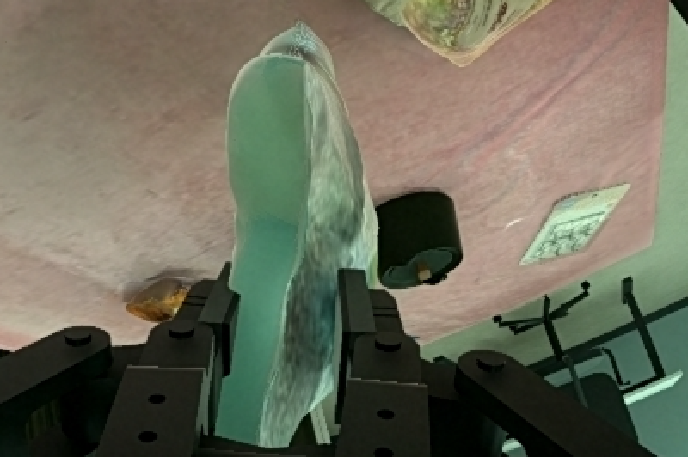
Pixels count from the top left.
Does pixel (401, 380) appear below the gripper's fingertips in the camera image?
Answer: yes
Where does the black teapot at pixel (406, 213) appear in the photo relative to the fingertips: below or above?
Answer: above
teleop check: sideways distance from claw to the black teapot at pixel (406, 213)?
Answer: right: 7.7 cm
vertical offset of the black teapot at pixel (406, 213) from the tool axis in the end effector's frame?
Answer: down: 9.0 cm
